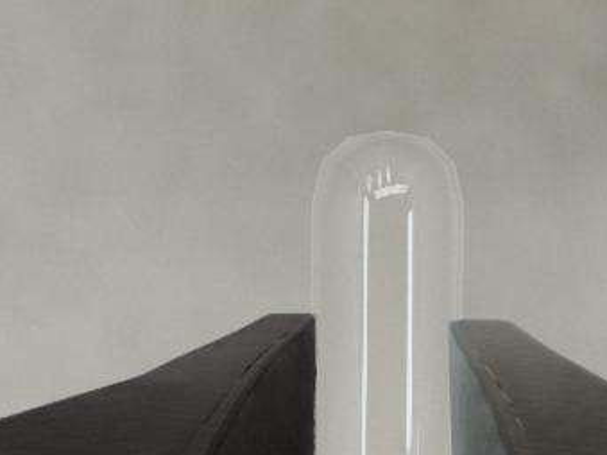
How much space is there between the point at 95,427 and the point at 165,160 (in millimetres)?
129

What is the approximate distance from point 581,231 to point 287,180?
4.4 cm

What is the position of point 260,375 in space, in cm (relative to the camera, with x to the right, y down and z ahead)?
(-0.2, 0.8, 6.3)

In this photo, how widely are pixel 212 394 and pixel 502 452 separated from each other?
0.01 metres

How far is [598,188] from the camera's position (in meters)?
0.17

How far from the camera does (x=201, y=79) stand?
0.578 feet

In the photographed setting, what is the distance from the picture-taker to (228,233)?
17.6 cm

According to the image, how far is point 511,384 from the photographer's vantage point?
0.06 metres

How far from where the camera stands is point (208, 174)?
0.579 ft

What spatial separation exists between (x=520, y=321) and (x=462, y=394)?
9.9 centimetres

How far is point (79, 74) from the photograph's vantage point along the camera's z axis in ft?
0.59

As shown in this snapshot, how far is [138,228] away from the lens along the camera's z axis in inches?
7.01

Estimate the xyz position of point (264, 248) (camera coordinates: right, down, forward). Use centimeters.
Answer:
(-0.6, 0.3, 17.6)

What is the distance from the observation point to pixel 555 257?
170 millimetres

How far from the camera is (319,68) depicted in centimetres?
17.4

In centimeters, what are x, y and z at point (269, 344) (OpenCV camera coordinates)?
(-0.2, 0.7, 7.4)
